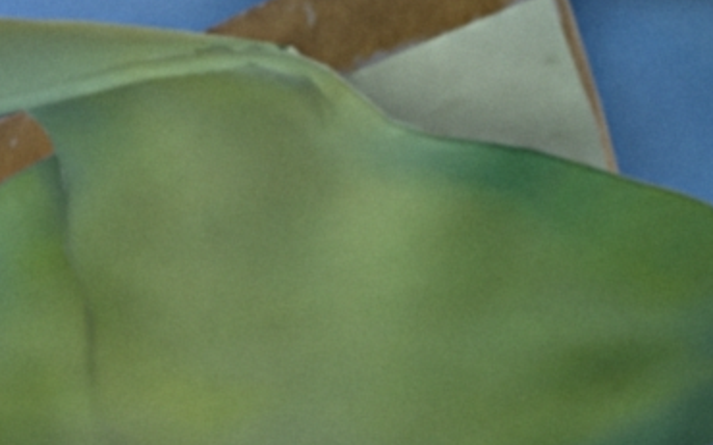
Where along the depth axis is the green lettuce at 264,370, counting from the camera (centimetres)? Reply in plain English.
From the viewpoint of this photo, the green lettuce at 264,370 is 8.6 cm away.
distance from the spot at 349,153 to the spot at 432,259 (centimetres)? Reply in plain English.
In the real scene, the spot at 349,153 and the spot at 432,259 are separated by 1.1 cm, point to point.
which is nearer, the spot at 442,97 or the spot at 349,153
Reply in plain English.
When the spot at 442,97 and the spot at 349,153 are compared by distance to the camera, the closer is the spot at 349,153.
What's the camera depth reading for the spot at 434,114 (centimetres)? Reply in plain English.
From the lens, the spot at 434,114 is about 10.3 cm away.
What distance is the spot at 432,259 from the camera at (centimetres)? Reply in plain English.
The spot at 432,259 appears at a camera distance of 8.2 cm.
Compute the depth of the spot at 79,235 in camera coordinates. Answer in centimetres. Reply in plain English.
The depth of the spot at 79,235 is 7.9 cm.
